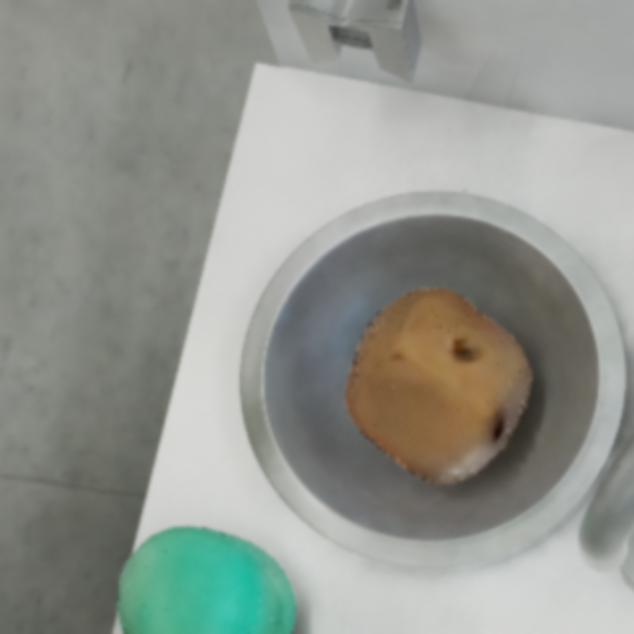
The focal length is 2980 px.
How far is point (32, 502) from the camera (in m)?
1.743
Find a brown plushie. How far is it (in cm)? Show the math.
Position in the image: (452, 383)
Edges: (368, 328), (506, 443)
Apparent size = sqrt((506 - 368)^2 + (443 - 328)^2) = 180 px
Physical size: about 7.7 cm
Distance from the camera = focal length * physical size / apparent size = 2980 * 7.7 / 180 = 127.5 cm
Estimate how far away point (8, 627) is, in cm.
172.5
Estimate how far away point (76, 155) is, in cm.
179.6
